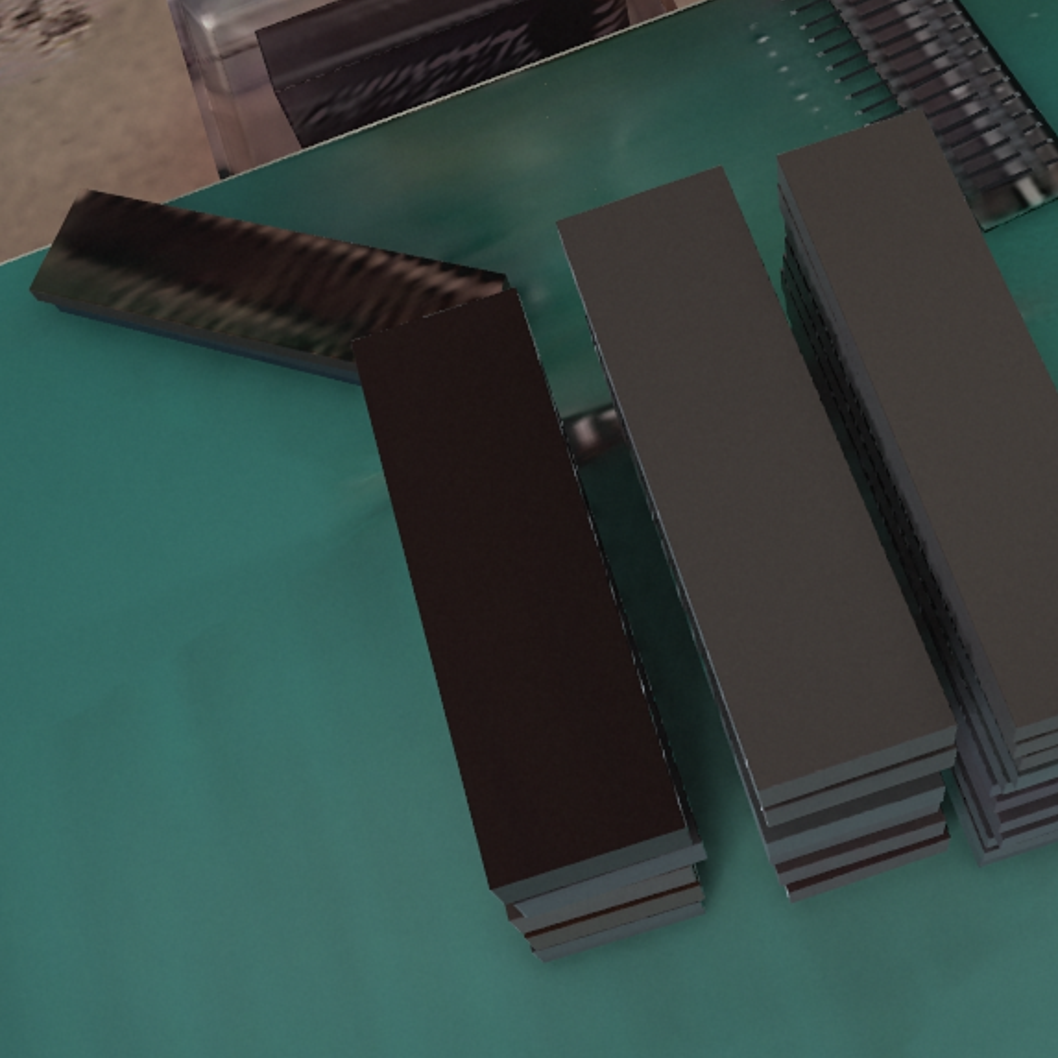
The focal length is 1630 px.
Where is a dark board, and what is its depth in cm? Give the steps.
Pixel: (519, 527)
Edges: (421, 623), (605, 566)
Span in the image = sqrt((605 - 421)^2 + (623 - 566)^2) = 193 px
Actual span ≈ 8.1 cm
Distance = focal length * actual span / span in the image = 1630 * 8.1 / 193 = 68.4 cm
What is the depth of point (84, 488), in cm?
91.4
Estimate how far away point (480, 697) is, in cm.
66.5
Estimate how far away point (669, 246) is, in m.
0.682
